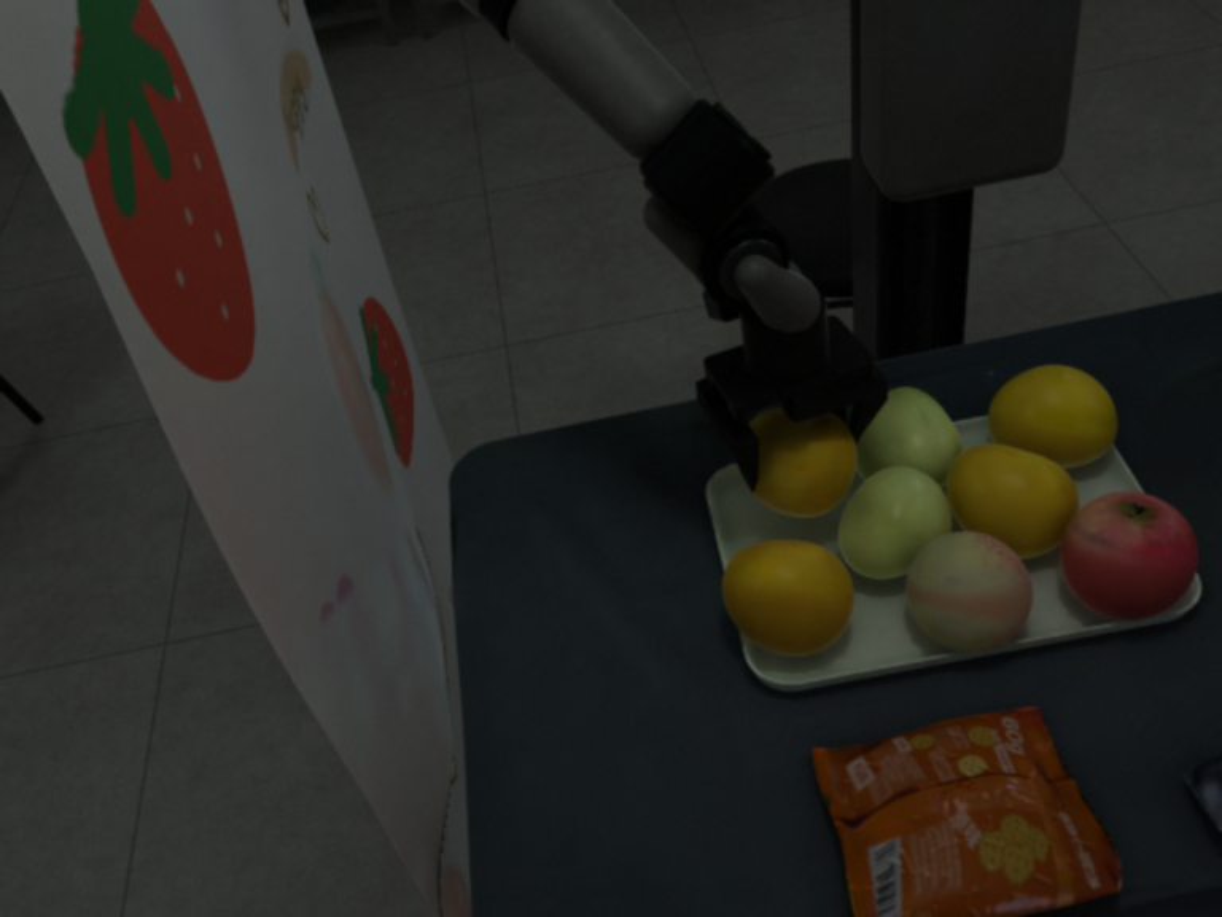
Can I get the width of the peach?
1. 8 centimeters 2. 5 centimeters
1
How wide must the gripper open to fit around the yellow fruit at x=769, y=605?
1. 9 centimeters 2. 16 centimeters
1
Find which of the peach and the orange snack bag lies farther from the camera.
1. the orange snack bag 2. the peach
2
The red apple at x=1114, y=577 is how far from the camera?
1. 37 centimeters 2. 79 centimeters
2
